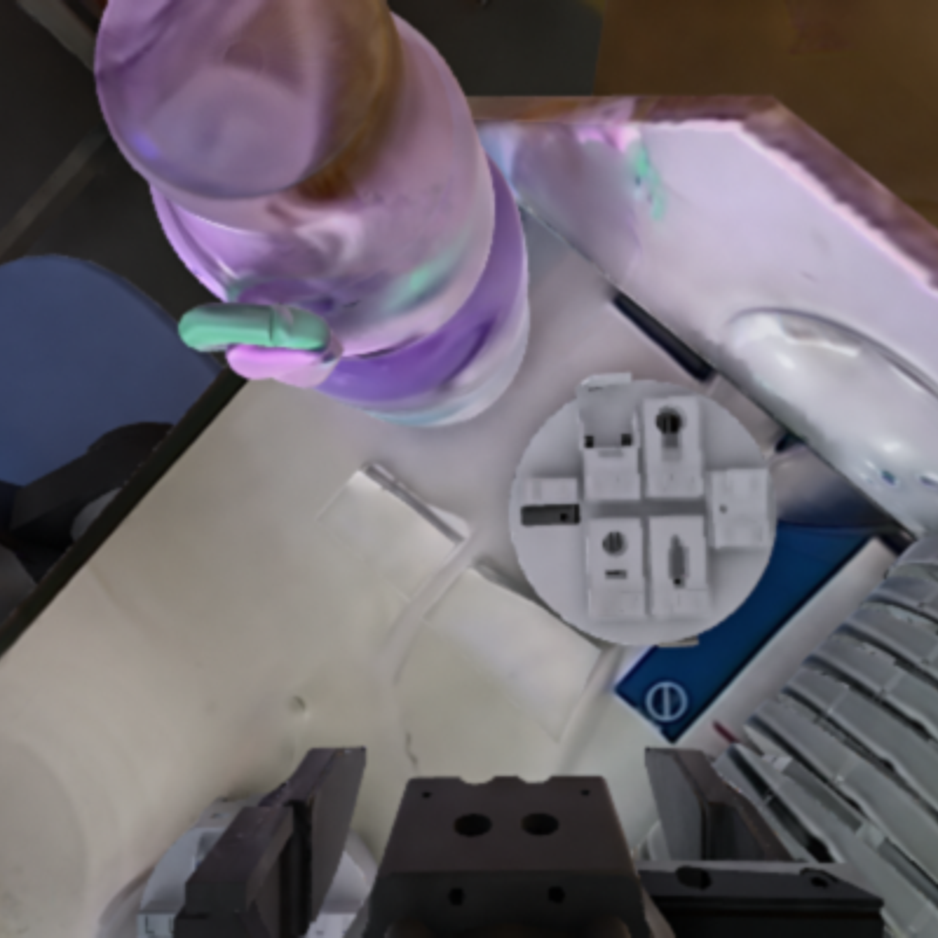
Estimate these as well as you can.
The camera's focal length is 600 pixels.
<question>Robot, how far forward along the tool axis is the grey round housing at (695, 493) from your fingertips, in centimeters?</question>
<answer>4.6cm more.</answer>
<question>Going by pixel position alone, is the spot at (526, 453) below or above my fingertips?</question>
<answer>In the camera image, the spot at (526, 453) is above the fingertips.</answer>
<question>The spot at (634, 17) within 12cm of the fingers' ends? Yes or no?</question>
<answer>no</answer>
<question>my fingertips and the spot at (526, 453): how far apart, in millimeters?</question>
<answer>My estimate: 110mm.</answer>
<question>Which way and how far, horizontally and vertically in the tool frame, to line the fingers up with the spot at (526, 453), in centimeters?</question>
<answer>Shift 0.9cm to the right and 9.4cm up.</answer>
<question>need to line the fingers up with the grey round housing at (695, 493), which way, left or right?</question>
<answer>Looks like right.</answer>
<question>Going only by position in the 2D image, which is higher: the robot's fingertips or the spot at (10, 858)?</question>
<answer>The robot's fingertips are higher in the 2D image.</answer>
